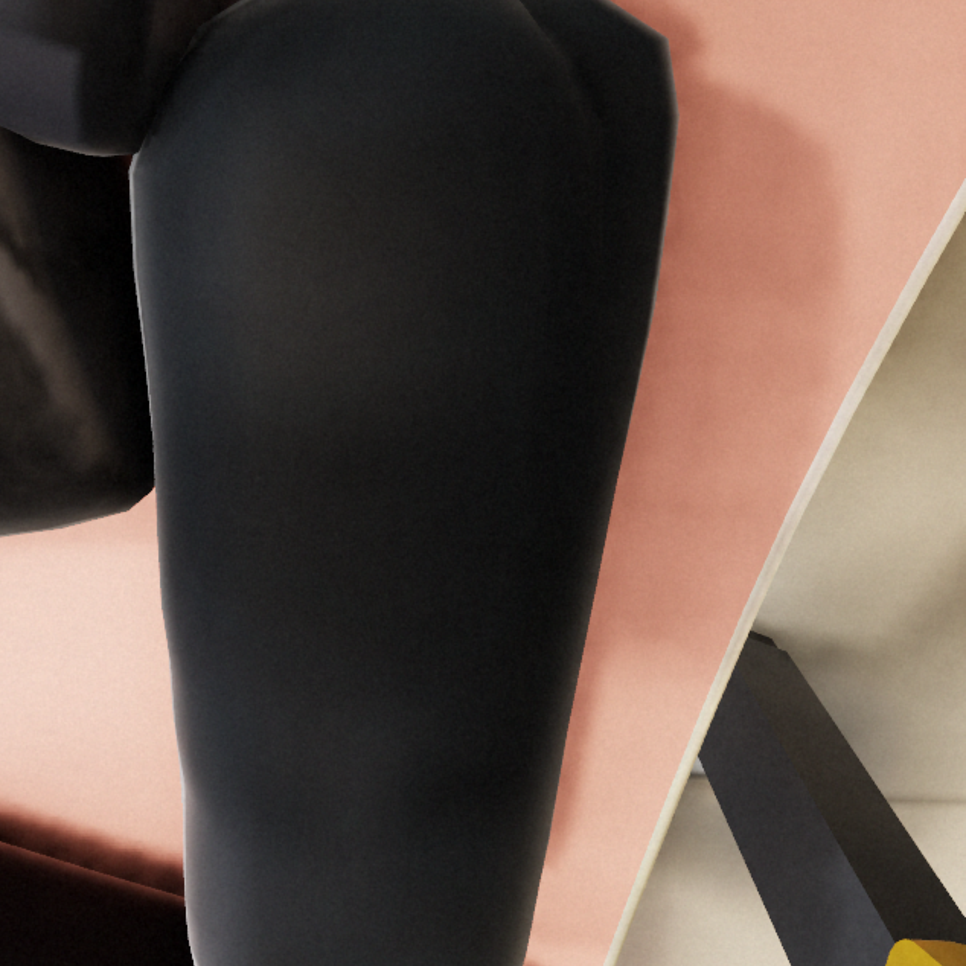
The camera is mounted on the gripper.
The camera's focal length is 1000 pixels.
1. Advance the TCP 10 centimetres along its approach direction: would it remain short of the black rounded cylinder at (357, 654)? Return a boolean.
false
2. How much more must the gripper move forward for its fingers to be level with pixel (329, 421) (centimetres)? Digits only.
5
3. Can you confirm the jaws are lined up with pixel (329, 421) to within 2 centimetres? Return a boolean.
false
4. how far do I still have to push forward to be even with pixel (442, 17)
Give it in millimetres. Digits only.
62
